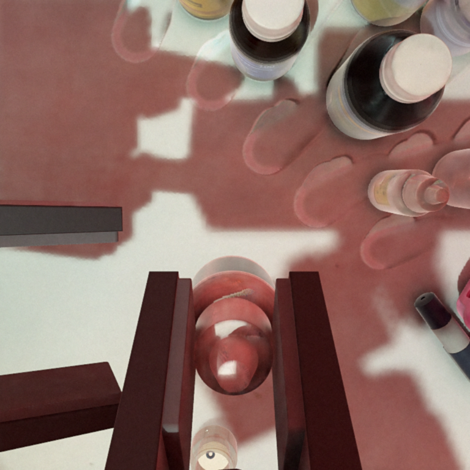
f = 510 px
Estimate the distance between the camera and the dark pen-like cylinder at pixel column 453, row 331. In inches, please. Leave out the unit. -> 12.5
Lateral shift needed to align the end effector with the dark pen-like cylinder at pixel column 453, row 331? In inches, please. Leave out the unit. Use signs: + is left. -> -5.3
